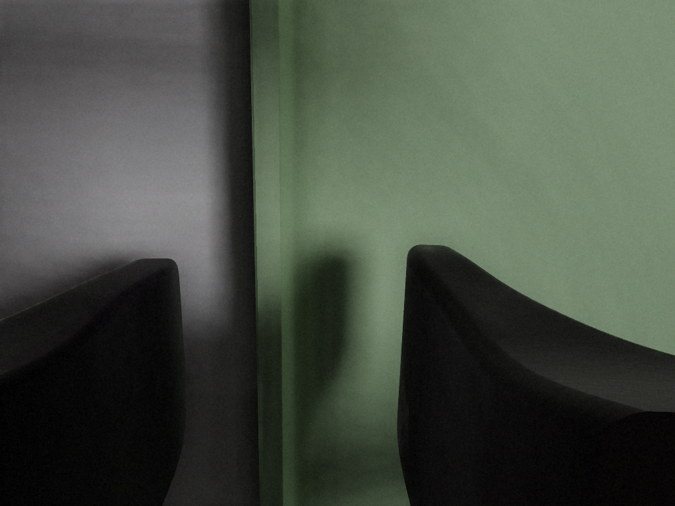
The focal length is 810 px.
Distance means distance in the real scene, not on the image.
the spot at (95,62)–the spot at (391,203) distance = 1.9 in
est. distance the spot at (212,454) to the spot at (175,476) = 0.3 in
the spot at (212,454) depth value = 5.3 in
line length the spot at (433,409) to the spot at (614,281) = 2.9 in
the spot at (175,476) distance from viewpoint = 5.3 in
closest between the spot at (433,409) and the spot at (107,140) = the spot at (433,409)
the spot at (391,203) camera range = 4.9 in
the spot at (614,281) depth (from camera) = 5.5 in
